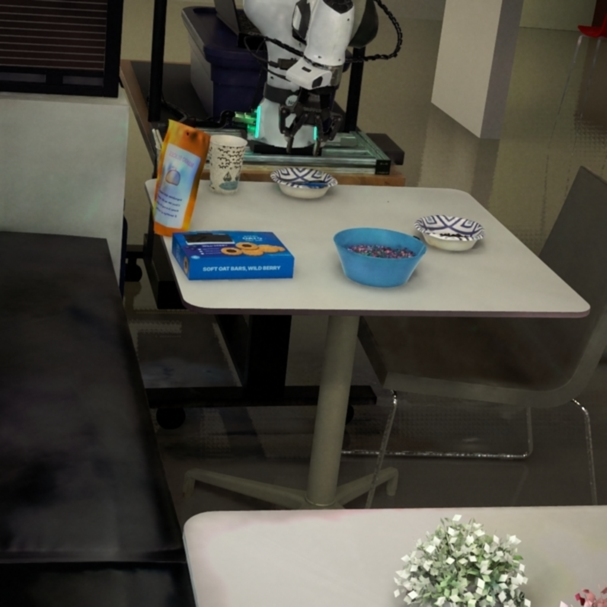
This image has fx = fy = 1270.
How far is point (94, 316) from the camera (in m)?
2.743
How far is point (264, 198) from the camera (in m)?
2.805
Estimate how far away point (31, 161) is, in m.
3.113
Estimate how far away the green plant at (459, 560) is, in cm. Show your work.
Actual span ≈ 12.4 cm
Opposite edges: (404, 560), (518, 560)
Span in the image = 518 − 404 = 114 px
Depth = focal length × actual span ÷ span in the image = 1270 × 12.4 ÷ 114 = 138.1 cm
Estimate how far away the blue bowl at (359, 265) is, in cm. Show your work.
Actual span ≈ 15.0 cm
Opposite edges: (337, 253), (418, 262)
Span in the image = √((418 − 337)² + (262 − 253)²) = 81 px
Depth = focal length × actual span ÷ span in the image = 1270 × 15.0 ÷ 81 = 235.2 cm
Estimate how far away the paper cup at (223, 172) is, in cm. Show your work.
Actual span ≈ 13.6 cm
Opposite edges: (221, 193), (229, 135)
Span in the image = √((229 − 221)² + (193 − 135)²) = 59 px
Depth = focal length × actual span ÷ span in the image = 1270 × 13.6 ÷ 59 = 292.7 cm
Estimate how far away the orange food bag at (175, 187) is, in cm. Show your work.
Actual span ≈ 21.8 cm
Opposite edges: (164, 235), (190, 126)
Span in the image = √((190 − 164)² + (235 − 126)²) = 112 px
Depth = focal length × actual span ÷ span in the image = 1270 × 21.8 ÷ 112 = 247.2 cm
